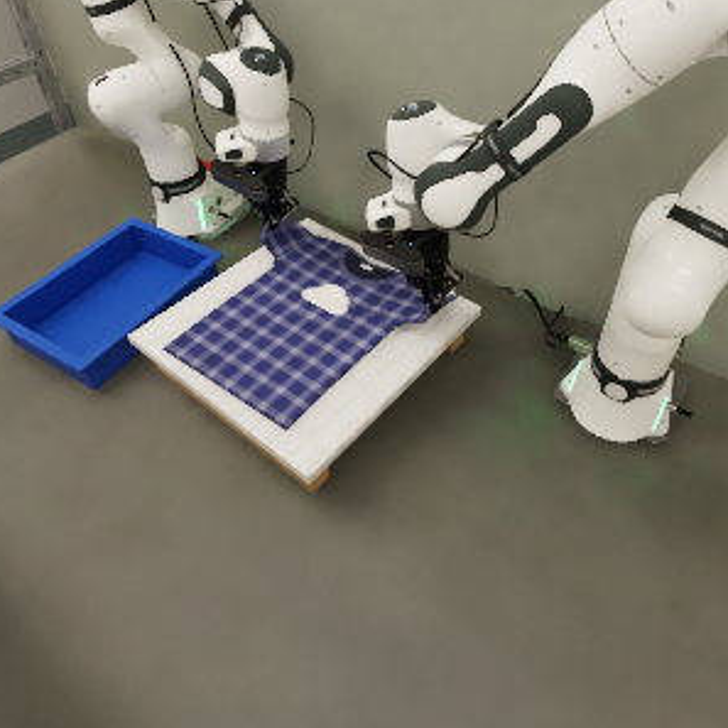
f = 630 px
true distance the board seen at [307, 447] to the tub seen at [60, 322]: 67cm.
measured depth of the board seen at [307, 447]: 99cm.
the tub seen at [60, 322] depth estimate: 132cm.
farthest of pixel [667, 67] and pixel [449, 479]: Pixel [449, 479].
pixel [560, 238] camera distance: 117cm.
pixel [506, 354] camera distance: 122cm.
